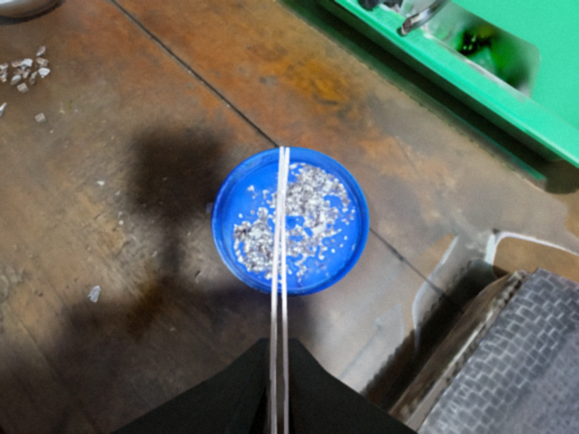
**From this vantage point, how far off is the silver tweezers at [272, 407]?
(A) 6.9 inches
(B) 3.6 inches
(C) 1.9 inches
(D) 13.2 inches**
B

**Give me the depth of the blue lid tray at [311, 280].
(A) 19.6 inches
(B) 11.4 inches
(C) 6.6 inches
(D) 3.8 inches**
C

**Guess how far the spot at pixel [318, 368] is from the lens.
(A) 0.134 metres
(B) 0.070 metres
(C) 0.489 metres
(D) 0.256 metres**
B

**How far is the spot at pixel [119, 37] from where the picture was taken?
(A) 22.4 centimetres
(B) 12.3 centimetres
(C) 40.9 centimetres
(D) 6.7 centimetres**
A

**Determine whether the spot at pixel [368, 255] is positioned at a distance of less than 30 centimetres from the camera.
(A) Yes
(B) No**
A

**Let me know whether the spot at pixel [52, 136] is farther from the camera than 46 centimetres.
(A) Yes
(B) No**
B

